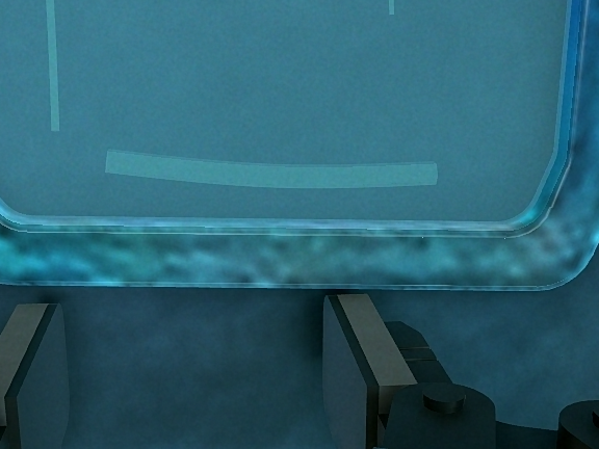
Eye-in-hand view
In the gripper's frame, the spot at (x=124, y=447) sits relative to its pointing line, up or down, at 0.020 meters down.
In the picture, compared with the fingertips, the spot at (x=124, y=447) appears lower.
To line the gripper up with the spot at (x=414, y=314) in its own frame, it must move 0.005 meters up.
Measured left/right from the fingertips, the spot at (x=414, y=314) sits 0.038 meters to the right.
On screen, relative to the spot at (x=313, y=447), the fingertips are higher.
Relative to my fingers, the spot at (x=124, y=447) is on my left.
